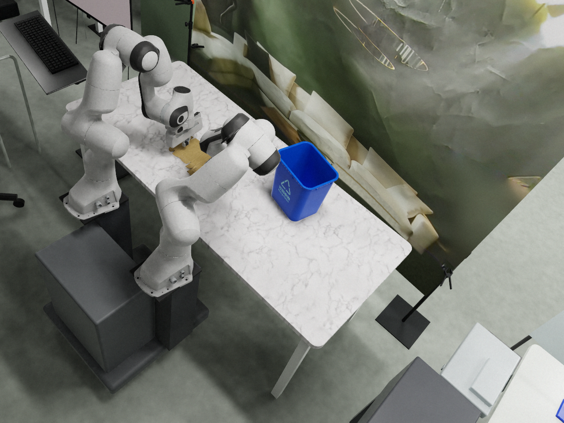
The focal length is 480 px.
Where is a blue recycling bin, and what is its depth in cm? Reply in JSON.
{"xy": [292, 187], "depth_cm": 193.8}
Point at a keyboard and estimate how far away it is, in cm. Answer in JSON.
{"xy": [46, 36], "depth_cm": 235.2}
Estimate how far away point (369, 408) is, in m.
1.825
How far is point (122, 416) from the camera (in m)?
2.131
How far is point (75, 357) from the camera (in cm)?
224.5
